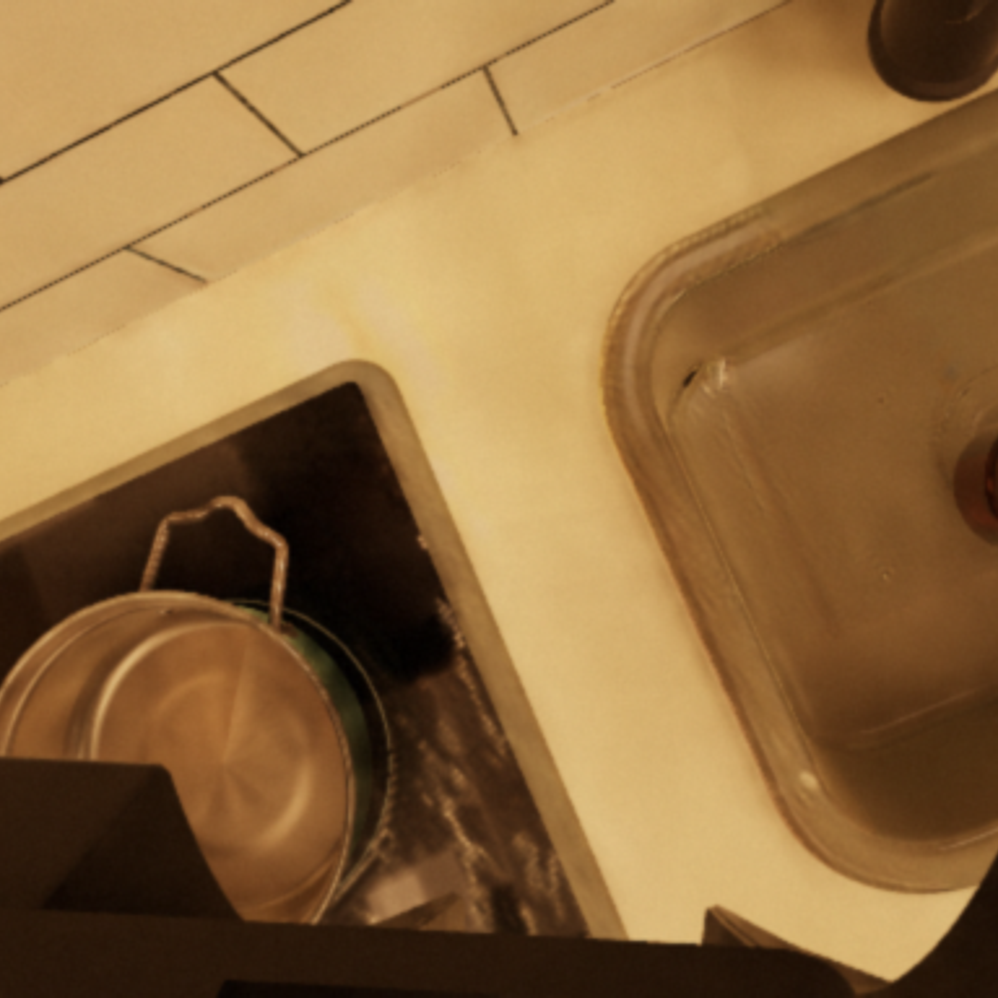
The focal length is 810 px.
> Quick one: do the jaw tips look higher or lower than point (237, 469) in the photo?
Lower
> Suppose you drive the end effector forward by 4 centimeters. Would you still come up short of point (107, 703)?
Yes
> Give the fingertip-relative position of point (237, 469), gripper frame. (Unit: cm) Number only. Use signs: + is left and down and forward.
+10.1, -4.7, +10.5
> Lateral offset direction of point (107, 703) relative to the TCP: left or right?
left
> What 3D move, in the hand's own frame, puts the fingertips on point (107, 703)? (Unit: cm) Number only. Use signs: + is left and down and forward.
+13.7, +1.3, +7.8
